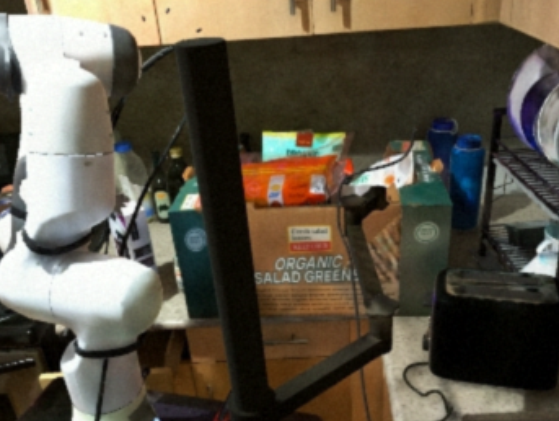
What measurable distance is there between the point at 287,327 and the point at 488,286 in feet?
1.73

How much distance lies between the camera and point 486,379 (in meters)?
1.07

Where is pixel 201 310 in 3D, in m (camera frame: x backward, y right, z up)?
(-1.351, -0.187, -0.243)

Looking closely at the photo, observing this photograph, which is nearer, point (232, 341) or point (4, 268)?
point (232, 341)

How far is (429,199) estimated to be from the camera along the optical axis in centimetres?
119.3

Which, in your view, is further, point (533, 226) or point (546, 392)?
point (533, 226)

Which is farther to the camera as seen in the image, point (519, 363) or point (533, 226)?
point (533, 226)

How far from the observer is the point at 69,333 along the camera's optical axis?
3.733 ft

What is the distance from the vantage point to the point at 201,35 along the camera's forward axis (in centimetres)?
137.9

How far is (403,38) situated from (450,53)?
147 mm

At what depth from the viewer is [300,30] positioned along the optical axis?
1.37 meters

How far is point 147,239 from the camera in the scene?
4.444 feet

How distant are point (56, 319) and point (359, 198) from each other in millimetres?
445

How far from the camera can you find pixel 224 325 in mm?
455

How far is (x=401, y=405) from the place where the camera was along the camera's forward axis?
3.468ft

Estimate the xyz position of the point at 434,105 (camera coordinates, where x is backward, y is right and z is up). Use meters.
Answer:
(-1.739, 0.473, 0.317)

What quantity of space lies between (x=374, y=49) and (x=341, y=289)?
0.76 m
